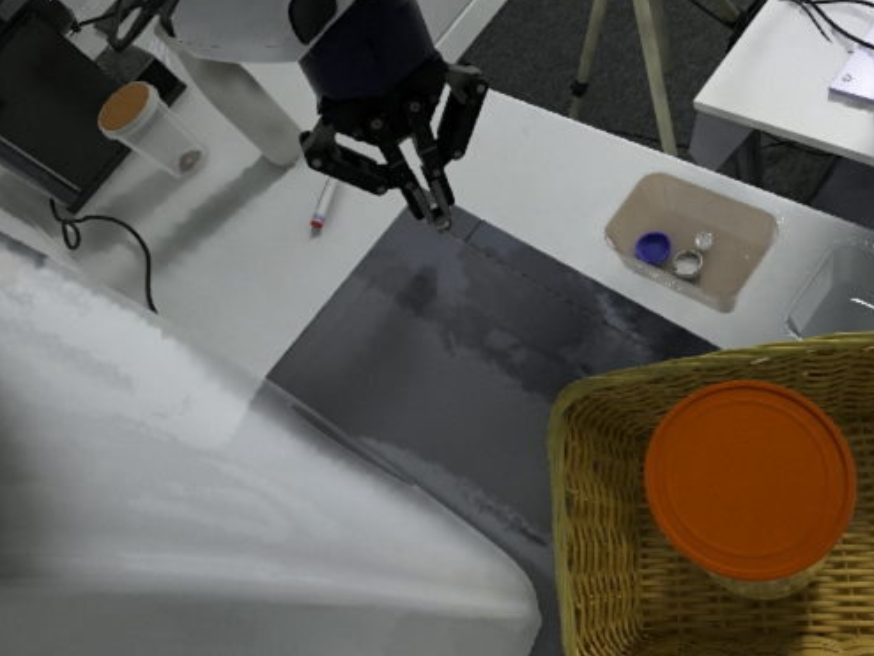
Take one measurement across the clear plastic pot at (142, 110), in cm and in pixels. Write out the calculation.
Actual size: about 8.6 cm
Edges: (136, 151), (175, 113)
Apparent size = sqrt((175 - 136)^2 + (151 - 113)^2) = 54 px
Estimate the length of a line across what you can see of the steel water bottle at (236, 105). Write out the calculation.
Actual size: about 7.0 cm
Edges: (224, 118), (259, 83)
Apparent size = sqrt((259 - 224)^2 + (118 - 83)^2) = 49 px
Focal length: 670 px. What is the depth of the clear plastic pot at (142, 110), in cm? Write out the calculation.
Depth = focal length * actual size / apparent size = 670 * 8.6 / 54 = 106.7 cm
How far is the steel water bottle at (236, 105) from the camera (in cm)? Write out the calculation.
Depth = focal length * actual size / apparent size = 670 * 7.0 / 49 = 95.7 cm
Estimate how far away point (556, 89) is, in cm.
215.7
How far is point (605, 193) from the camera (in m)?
0.813
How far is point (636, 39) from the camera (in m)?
2.126
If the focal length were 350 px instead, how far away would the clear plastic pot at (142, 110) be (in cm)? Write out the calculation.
Depth = focal length * actual size / apparent size = 350 * 8.6 / 54 = 55.7 cm
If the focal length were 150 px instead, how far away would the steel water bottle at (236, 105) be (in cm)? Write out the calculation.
Depth = focal length * actual size / apparent size = 150 * 7.0 / 49 = 21.4 cm
